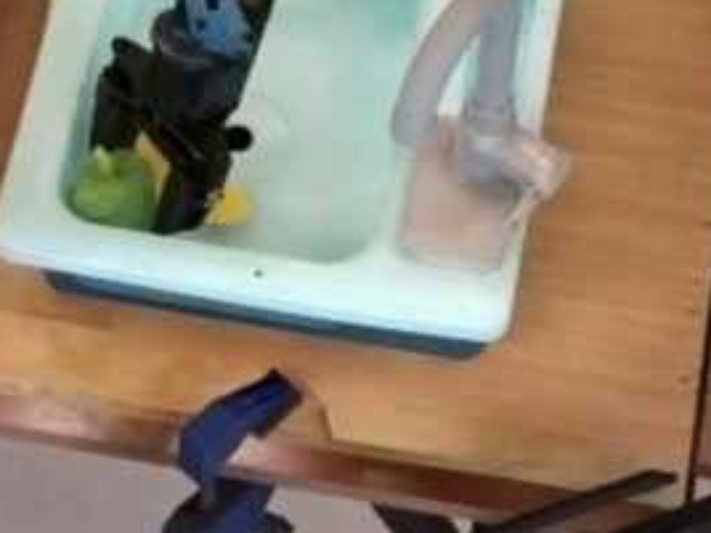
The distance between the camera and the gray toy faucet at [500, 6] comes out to 4.3 feet.
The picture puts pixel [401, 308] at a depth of 4.7 feet.
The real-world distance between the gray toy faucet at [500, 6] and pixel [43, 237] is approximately 0.9 feet.
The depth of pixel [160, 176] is 4.9 feet.
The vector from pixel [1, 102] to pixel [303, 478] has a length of 0.9 feet.
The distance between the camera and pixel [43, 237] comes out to 4.7 feet.
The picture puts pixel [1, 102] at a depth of 5.2 feet.
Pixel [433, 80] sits 4.2 feet from the camera.
